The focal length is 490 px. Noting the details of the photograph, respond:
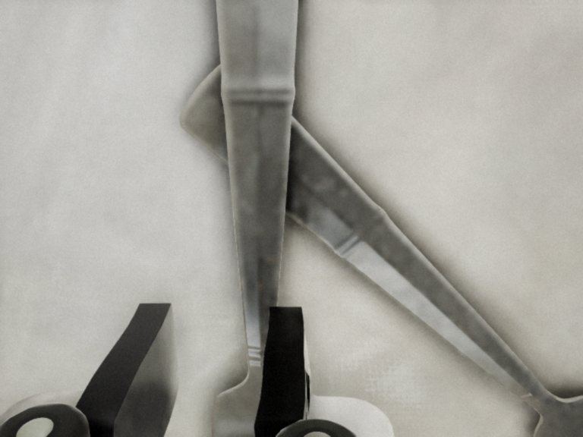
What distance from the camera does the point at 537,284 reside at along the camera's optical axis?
0.133 m

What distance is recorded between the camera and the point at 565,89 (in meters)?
0.119

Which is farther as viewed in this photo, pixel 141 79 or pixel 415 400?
pixel 415 400

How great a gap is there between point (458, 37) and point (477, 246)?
53 mm

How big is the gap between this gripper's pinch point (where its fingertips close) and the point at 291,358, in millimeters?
27

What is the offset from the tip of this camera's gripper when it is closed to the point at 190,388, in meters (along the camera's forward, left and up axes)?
(0.035, 0.015, -0.021)

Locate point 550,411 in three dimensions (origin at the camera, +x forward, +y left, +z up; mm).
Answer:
(139, -73, -54)

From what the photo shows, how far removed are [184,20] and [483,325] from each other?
10.5 cm

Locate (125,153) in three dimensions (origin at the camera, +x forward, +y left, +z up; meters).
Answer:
(0.120, 0.040, 0.016)

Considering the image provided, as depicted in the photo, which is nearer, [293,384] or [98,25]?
[293,384]

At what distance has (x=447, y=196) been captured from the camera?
126 mm

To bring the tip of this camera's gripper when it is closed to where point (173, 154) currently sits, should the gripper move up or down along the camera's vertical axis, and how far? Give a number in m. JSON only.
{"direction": "up", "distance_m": 0.043}

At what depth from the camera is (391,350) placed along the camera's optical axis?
139mm

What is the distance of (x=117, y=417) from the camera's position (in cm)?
6.9

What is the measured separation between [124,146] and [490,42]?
90mm

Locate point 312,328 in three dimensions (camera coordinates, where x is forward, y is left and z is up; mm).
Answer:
(136, -6, -30)

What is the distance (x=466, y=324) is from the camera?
12.7 centimetres

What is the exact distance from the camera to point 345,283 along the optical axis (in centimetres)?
13.2

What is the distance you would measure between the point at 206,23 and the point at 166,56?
1.2 centimetres

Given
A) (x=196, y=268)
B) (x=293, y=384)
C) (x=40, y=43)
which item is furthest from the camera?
(x=196, y=268)

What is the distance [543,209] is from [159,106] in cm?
10.0

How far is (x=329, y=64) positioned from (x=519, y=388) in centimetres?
9.8

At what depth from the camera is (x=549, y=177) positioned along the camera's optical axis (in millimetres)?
125

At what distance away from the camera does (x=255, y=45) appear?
0.350 ft

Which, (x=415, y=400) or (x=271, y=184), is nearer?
(x=271, y=184)

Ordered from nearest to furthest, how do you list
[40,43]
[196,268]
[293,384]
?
[293,384], [40,43], [196,268]

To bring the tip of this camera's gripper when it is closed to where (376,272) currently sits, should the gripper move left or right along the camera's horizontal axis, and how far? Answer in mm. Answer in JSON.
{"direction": "right", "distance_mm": 35}
